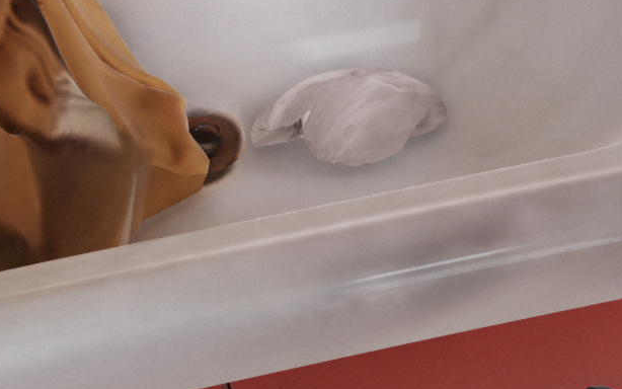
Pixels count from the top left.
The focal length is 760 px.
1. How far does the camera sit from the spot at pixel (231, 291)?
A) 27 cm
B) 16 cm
A
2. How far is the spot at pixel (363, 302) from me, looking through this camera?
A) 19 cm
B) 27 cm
B
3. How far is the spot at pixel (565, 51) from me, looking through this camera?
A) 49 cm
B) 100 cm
A
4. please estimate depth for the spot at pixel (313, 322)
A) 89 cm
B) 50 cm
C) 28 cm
C
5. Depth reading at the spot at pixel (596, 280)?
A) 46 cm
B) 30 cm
B
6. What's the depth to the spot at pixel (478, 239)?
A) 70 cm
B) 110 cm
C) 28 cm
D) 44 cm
C
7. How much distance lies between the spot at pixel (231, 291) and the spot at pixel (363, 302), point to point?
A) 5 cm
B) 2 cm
A
